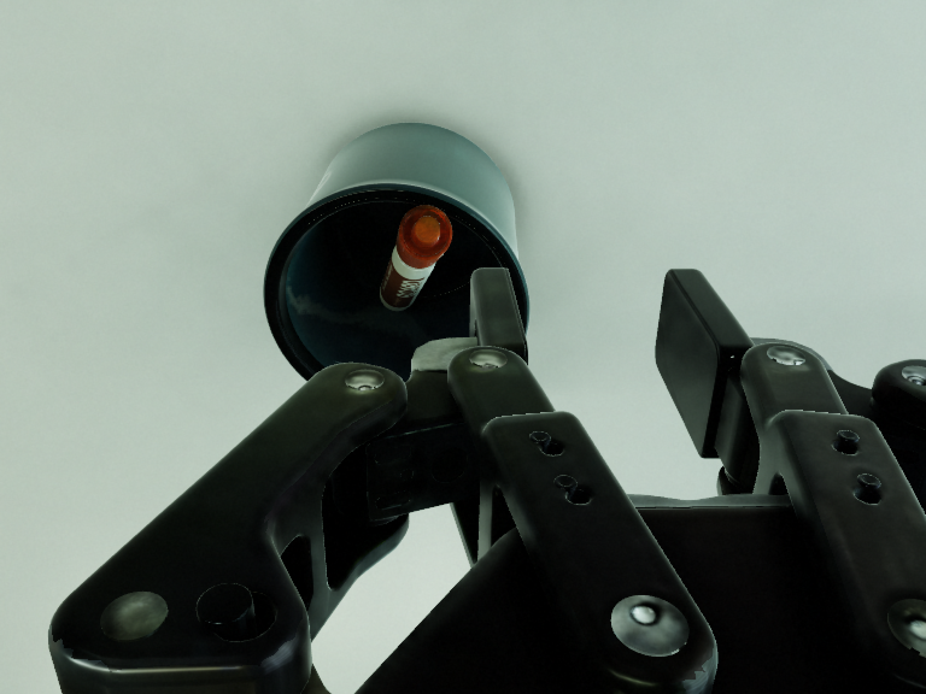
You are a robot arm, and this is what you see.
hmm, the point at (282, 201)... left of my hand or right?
That's left.
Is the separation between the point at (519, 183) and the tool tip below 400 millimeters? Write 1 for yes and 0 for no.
1
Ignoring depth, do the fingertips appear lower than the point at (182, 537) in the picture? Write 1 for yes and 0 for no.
0.
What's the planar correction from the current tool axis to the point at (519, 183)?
Aligning the claw with the point at (519, 183) in the gripper frame takes 11 millimeters right and 43 millimeters down.
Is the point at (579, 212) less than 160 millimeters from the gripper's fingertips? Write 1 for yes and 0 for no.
0
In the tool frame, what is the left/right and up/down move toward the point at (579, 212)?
To line the gripper up with the point at (579, 212) in its own frame, it should move 40 millimeters right and 57 millimeters down.
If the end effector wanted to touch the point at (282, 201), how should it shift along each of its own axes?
It's 103 millimeters left, 53 millimeters down and 238 millimeters forward in the gripper's frame.
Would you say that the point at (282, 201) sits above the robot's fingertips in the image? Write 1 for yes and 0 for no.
1.
